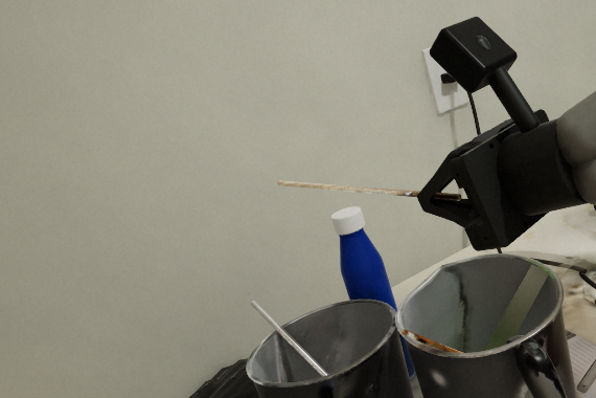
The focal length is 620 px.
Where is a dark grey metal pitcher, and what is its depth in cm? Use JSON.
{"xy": [464, 305], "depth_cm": 72.2}
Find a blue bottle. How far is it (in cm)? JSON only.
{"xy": [357, 263], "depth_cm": 73.7}
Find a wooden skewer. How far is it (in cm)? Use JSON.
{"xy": [291, 182], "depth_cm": 61.3}
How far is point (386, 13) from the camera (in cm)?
103.6
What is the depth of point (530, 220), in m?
0.416
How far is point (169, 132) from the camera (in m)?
0.881
